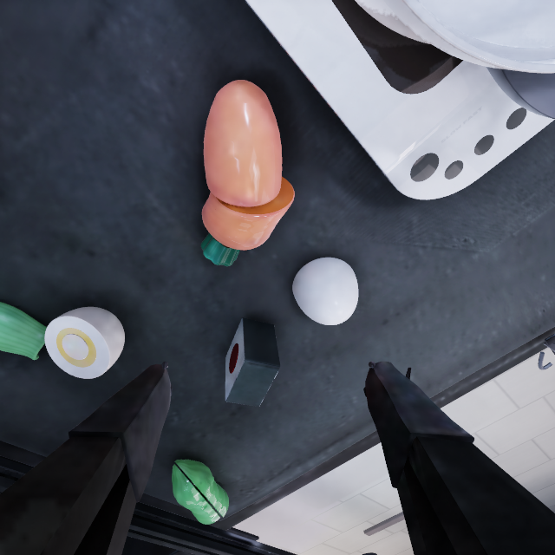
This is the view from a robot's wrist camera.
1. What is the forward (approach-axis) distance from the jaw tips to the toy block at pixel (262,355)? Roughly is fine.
6 cm forward.
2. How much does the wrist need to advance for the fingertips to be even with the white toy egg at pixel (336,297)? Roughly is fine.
That'd be 7 cm.
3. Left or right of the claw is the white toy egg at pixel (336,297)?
The answer is right.
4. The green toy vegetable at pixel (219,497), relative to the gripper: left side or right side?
Left, no doubt.
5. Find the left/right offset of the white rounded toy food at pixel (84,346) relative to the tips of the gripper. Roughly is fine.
10 cm to the left, approximately.
